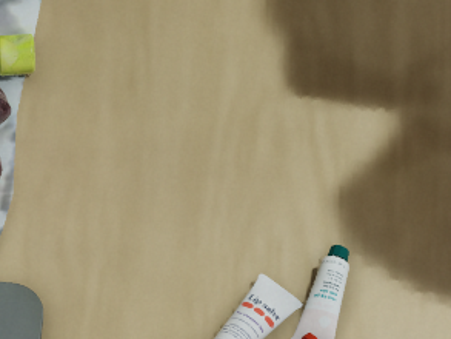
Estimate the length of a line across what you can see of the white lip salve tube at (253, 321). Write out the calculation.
True span ~ 2.3 cm
Edge pixels: (235, 309), (269, 333)
Span in pixels = sqrt((269 - 235)**2 + (333 - 309)**2) = 42 px
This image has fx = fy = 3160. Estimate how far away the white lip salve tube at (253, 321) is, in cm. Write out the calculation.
Depth = focal length * true span / span in pixels = 3160 * 2.3 / 42 = 173.0 cm
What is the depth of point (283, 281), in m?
1.774
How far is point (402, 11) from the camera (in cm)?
190.3
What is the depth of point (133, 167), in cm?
182.6
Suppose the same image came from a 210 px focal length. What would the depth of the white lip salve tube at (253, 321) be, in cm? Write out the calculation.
Depth = focal length * true span / span in pixels = 210 * 2.3 / 42 = 11.5 cm
